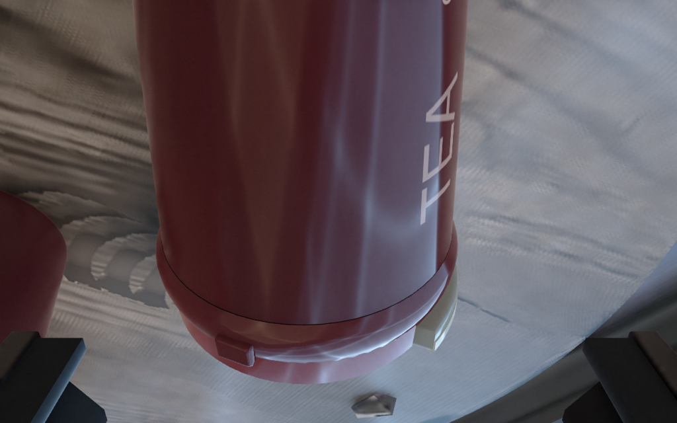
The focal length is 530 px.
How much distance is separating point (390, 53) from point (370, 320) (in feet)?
0.21

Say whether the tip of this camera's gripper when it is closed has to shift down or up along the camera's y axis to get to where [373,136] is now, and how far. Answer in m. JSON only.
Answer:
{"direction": "up", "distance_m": 0.035}

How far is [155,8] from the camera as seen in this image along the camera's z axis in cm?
9.5

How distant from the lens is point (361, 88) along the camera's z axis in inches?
3.73

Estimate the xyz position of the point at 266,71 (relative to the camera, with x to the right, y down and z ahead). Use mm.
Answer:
(-12, -24, 91)

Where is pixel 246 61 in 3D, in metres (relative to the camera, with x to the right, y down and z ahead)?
(-0.016, -0.026, 0.091)

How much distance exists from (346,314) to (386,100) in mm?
52

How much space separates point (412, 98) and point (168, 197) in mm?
59

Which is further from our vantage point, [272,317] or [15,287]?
[15,287]

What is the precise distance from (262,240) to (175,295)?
0.04 m

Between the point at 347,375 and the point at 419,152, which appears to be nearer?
the point at 419,152

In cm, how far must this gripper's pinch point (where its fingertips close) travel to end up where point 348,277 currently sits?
1.5

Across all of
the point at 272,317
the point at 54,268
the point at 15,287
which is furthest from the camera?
the point at 54,268

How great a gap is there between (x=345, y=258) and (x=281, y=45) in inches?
1.86

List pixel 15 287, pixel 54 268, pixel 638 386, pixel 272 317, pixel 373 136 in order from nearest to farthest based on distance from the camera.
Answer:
pixel 638 386 → pixel 373 136 → pixel 272 317 → pixel 15 287 → pixel 54 268

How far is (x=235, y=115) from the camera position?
0.318 ft

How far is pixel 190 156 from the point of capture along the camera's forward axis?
0.11m

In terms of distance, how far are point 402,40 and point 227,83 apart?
0.03m

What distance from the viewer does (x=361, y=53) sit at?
9.1 centimetres

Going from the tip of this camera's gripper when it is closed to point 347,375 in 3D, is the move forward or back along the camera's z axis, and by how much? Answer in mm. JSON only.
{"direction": "forward", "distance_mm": 34}

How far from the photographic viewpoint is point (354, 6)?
0.09 meters

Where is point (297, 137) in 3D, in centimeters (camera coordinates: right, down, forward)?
(-0.8, -1.4, 9.8)

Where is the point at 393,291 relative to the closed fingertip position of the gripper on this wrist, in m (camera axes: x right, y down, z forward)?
(0.014, -0.002, 0.022)

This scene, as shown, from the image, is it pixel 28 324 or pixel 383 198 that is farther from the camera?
pixel 28 324

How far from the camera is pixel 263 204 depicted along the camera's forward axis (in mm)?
106

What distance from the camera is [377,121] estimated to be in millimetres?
99

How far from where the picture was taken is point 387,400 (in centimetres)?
32.9
